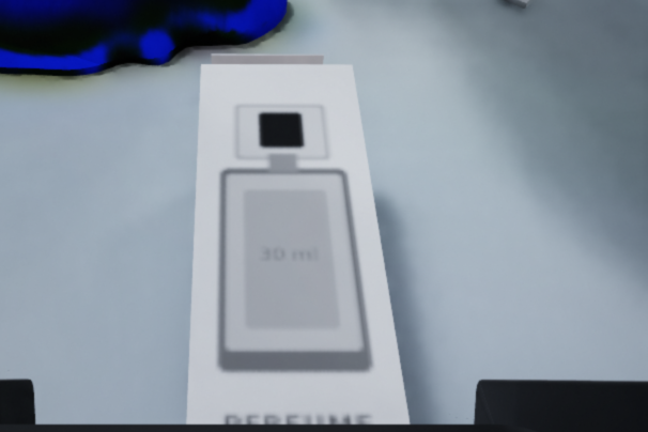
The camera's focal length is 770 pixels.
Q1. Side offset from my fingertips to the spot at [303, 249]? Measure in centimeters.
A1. right: 1 cm

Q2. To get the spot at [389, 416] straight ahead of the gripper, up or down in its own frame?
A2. down

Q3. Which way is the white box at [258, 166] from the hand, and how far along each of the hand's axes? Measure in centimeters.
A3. right: 0 cm; up: 3 cm; forward: 8 cm

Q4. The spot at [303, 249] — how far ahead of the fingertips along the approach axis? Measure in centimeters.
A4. ~6 cm

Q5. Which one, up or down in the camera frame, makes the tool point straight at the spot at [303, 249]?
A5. up

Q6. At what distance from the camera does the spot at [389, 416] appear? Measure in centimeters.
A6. ~14 cm

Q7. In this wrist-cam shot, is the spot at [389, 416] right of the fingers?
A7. yes

